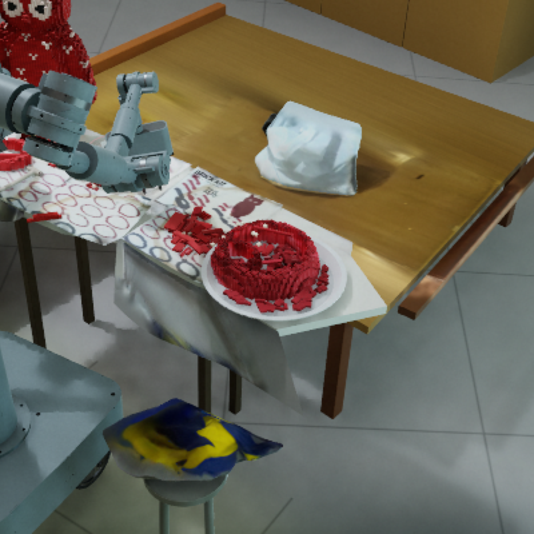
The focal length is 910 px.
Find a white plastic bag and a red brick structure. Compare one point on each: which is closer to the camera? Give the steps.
White plastic bag: pixel (309, 148), depth ≈ 315.0 cm
Red brick structure: pixel (244, 234), depth ≈ 235.7 cm
Depths: 235.7 < 315.0
Closer to the camera: red brick structure
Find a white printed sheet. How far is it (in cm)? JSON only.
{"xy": [28, 195], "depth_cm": 246.4}
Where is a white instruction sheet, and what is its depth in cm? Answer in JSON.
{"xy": [234, 199], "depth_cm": 253.9}
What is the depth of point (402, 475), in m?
2.834
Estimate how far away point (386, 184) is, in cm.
327.5
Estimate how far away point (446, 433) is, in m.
2.989
